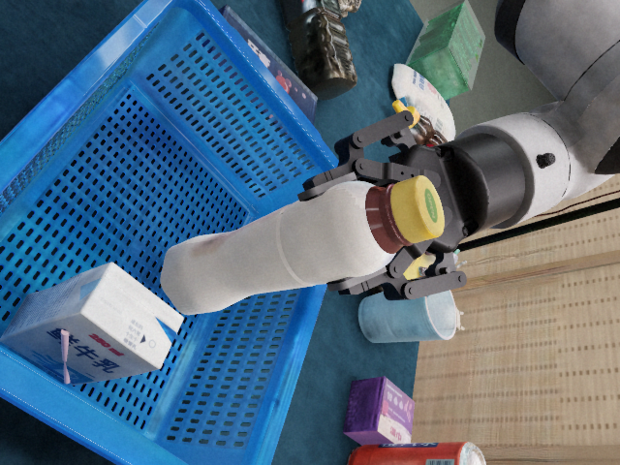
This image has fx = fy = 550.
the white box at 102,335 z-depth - 327 millimeters
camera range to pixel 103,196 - 464 millimeters
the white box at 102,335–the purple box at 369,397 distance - 387 millimeters
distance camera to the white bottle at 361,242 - 338 millimeters
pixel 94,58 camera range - 369 millimeters
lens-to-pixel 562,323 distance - 1353 millimeters
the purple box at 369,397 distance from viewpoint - 638 millimeters
